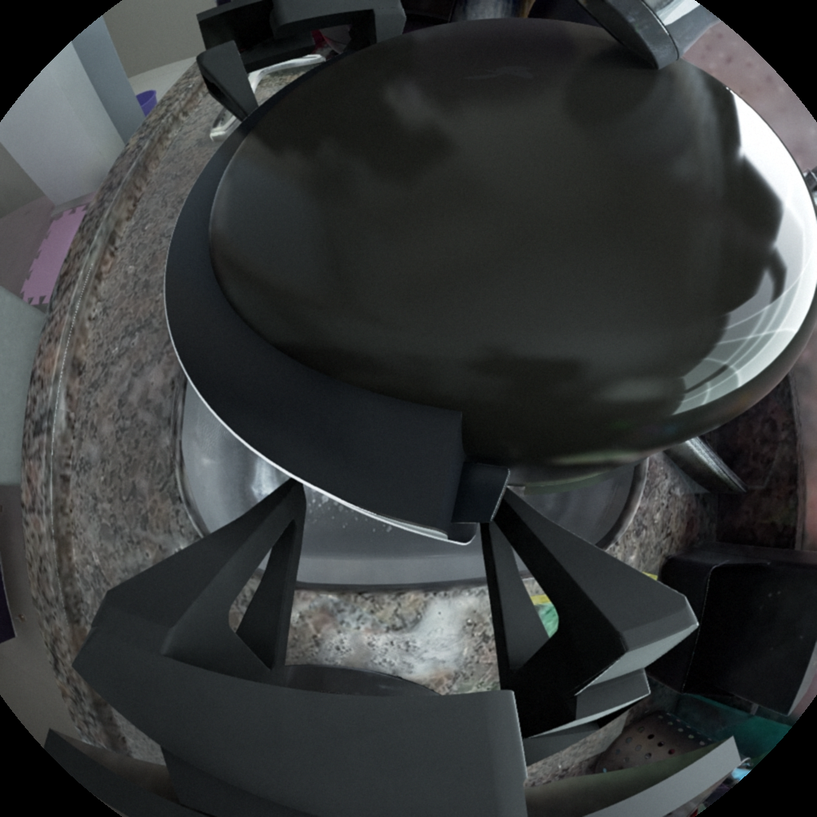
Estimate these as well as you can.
In this picture, the steel sink seen at 172,446 is left of the gripper or right?
Answer:
left
How far must the arm move sideways so the gripper is aligned with the spot at 240,184, in cm?
Answer:
left 4.5 cm
Along the approach direction, how far must the gripper still advance to reach the steel sink seen at 172,446, in cm?
Answer:
5.8 cm
distance camera the spot at 240,184
Answer in cm.
Answer:
8.1 cm
Along the approach axis only, how far from the fingertips to the spot at 359,47, in cm?
Answer:
13.7 cm
How far is it, along the gripper's heading, from the fingertips to the spot at 305,63, in cm?
Answer:
31.3 cm
how far is the spot at 240,184 off the gripper line vertically in the hand cam
Answer in cm.
Answer:
up 10.0 cm
how far up or down should you move the gripper, in its own frame, to line up on the spot at 305,63, in cm?
Answer:
up 29.5 cm
